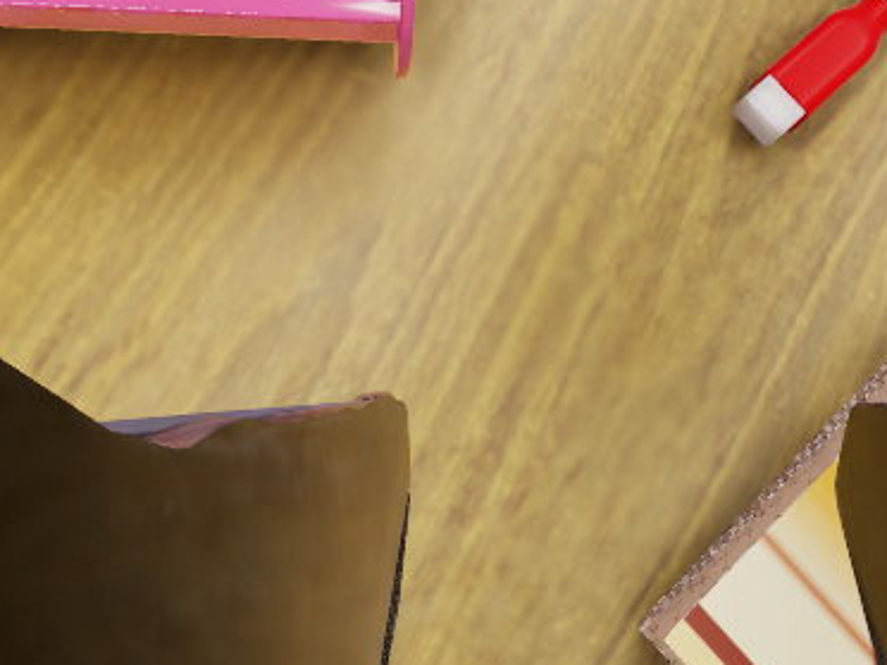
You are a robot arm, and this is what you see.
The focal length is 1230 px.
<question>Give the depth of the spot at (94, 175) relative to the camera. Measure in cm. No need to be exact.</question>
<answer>24 cm</answer>
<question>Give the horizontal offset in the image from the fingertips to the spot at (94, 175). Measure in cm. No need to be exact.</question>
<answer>Left 10 cm</answer>
